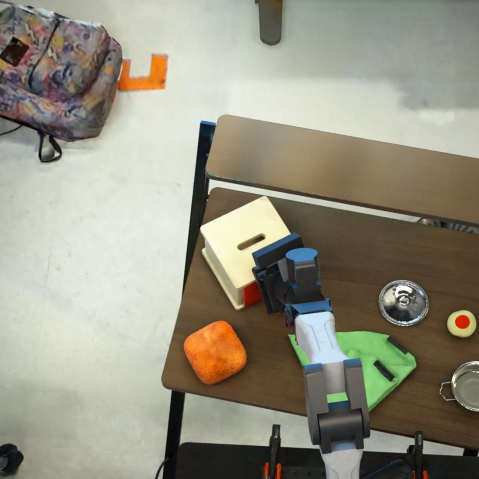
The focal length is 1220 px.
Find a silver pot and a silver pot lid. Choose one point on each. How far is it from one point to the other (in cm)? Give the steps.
Silver pot: pixel (466, 387), depth ~ 231.1 cm
Silver pot lid: pixel (402, 295), depth ~ 239.8 cm
Gap across the image ~ 20.3 cm
Depth gap = 239.8 - 231.1 = 8.7 cm
Distance = sqrt(gap across the image**2 + depth gap**2) = sqrt(20.3**2 + 8.7**2) = 22.1 cm
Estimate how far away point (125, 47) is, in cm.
357.9
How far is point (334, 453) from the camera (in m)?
1.90
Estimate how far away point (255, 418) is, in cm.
303.4
